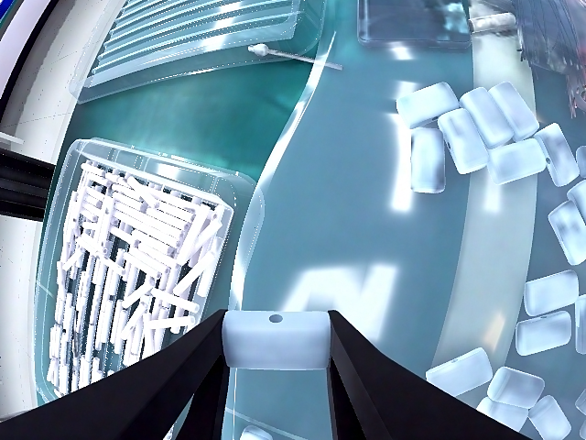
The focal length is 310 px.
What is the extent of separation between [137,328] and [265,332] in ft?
0.532

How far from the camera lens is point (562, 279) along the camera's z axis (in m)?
0.112

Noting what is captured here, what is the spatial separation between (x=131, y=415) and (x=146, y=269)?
17.4cm

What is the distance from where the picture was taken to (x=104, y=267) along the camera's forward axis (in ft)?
0.709

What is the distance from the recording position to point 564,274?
4.44 inches

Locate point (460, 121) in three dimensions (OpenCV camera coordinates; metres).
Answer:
(0.086, -0.051, 0.136)

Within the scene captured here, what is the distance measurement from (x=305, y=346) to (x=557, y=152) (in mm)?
159

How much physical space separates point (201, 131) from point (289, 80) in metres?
0.072

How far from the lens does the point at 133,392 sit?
39mm

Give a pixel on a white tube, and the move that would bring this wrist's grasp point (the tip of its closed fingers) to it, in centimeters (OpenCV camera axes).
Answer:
(107,210), offset (-13.7, -4.1, 11.1)

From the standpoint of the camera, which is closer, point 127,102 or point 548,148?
point 548,148

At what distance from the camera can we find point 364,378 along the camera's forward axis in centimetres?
4.7

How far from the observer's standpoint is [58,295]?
23.6 cm

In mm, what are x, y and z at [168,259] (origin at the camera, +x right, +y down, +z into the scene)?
(-80, 26, 184)

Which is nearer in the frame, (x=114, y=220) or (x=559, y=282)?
(x=559, y=282)

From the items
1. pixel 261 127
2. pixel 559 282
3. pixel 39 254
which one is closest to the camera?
pixel 559 282

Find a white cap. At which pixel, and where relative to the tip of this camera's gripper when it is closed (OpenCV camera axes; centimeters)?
(532, 333), offset (12.6, 2.4, 2.1)

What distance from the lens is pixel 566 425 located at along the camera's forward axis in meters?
0.093

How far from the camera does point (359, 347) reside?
0.061 m
